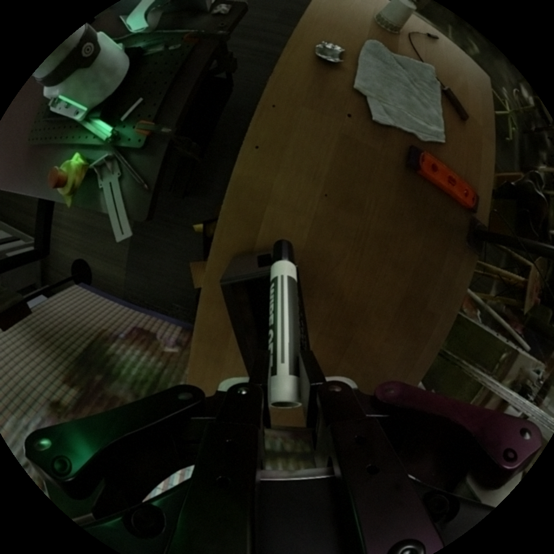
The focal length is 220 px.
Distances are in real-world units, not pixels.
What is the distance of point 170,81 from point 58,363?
3.213 feet

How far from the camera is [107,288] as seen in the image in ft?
3.844

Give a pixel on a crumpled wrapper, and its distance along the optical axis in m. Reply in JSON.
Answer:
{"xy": [322, 51], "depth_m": 0.242}

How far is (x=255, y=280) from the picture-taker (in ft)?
1.138

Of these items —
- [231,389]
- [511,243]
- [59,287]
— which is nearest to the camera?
[231,389]

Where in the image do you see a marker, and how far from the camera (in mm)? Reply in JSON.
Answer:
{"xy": [287, 382], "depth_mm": 96}

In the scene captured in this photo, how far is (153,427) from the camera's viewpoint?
0.136ft

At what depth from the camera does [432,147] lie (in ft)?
1.027

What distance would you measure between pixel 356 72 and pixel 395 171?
21.4 centimetres

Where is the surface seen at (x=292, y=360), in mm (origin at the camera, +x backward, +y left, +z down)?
(-104, -8, 42)

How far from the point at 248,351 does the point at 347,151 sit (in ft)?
1.103

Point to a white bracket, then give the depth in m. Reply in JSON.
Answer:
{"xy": [107, 173], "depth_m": 0.301}

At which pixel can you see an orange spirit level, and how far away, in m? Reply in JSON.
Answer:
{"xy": [449, 179], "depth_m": 0.329}

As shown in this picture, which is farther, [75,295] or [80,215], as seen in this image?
[80,215]

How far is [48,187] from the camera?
28.3cm

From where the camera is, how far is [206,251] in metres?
1.059

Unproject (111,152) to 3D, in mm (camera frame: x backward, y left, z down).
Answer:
(-294, 325, -245)

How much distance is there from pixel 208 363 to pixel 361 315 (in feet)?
1.016

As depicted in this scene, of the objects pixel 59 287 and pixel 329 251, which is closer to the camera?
pixel 329 251

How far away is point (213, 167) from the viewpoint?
1060 mm

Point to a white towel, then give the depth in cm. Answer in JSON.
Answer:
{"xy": [408, 100], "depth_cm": 27.4}

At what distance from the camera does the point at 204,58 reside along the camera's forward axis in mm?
260
